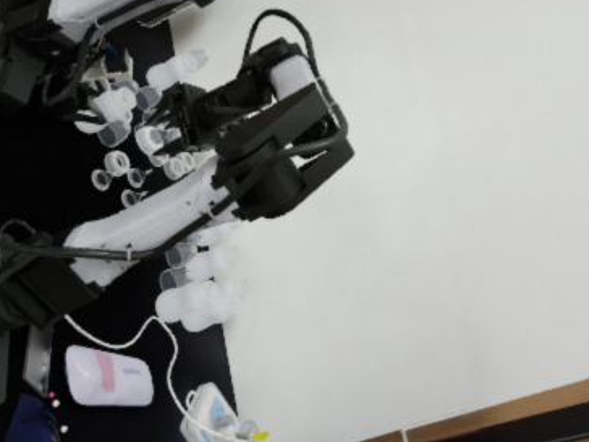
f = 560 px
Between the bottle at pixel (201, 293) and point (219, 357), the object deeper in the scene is point (219, 357).
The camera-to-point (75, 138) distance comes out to 937 mm.
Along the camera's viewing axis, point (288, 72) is 720 mm out.
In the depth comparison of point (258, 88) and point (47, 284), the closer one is point (47, 284).
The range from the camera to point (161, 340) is 980 mm.
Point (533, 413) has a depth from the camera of 902 mm.
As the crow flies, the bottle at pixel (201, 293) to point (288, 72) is 409 mm.
